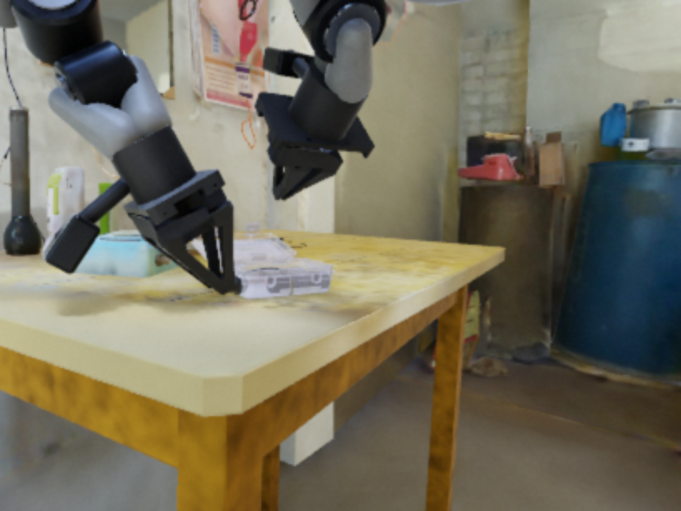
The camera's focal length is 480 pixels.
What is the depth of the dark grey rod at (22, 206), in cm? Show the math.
True size ~ 18.6 cm
Endpoints: (22, 121), (22, 255)
Size in pixels = 255 - 121 = 134 px
Depth = focal length * true size / size in pixels = 480 * 18.6 / 134 = 66.6 cm
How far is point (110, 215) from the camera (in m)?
0.765
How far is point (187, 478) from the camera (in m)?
0.340
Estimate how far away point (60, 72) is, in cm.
37.3
